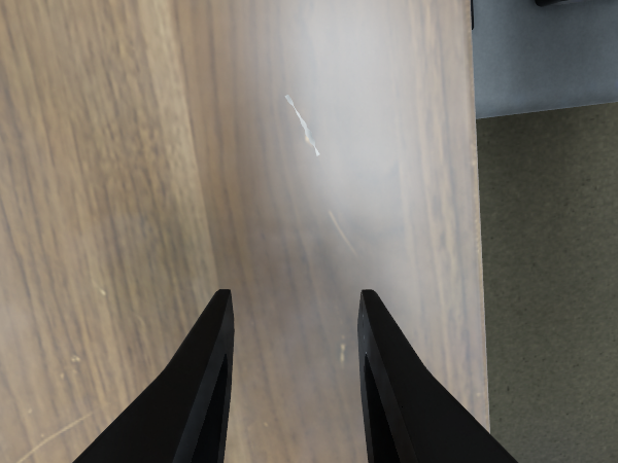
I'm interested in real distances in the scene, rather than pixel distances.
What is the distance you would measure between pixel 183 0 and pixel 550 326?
3.856ft

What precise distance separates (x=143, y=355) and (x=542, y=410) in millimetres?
1219

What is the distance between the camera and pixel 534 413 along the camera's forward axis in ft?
4.10

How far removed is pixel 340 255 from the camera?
0.23 meters

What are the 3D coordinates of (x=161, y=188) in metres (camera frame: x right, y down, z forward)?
(-0.058, -0.017, 0.216)

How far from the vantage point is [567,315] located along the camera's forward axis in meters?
1.19

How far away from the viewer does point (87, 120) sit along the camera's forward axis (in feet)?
0.68

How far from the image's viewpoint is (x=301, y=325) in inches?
9.17

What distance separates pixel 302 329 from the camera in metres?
0.23

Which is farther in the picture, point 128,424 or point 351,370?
point 351,370

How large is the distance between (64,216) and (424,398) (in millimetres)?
175

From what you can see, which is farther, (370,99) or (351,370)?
(351,370)

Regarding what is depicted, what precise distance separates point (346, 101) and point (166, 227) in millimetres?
87

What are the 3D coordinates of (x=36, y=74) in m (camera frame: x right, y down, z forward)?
(-0.102, -0.059, 0.204)

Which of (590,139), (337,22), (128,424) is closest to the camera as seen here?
(128,424)

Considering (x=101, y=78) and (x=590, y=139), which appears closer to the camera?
(x=101, y=78)

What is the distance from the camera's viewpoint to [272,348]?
236mm

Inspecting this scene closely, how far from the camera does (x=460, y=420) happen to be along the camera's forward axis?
0.09m

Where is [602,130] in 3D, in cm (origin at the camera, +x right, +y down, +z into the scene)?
(56.6, -19.6, 107.9)

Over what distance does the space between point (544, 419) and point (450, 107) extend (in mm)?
1236

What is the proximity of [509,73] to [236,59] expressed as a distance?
0.76 metres

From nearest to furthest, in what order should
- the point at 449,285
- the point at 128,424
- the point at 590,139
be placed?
the point at 128,424 < the point at 449,285 < the point at 590,139

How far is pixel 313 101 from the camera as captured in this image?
0.682ft
